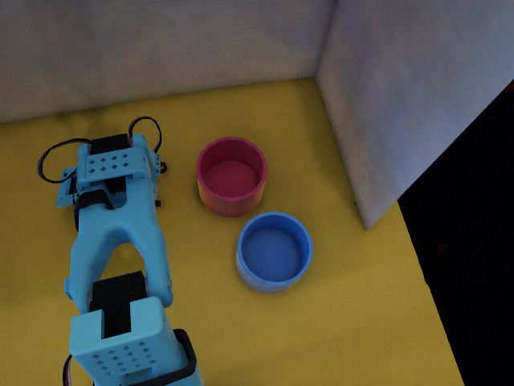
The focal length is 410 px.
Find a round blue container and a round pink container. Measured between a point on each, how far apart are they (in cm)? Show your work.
Round blue container: pixel (280, 251), depth ≈ 48.4 cm
Round pink container: pixel (224, 182), depth ≈ 51.1 cm
Difference in the image plane ≈ 10.7 cm
Depth difference = 51.1 - 48.4 = 2.7 cm
Distance = √(difference in the image plane² + depth difference²) = √(10.7² + 2.7²) = 11.0 cm
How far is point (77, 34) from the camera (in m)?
0.427
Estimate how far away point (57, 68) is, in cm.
46.2
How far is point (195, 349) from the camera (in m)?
0.440
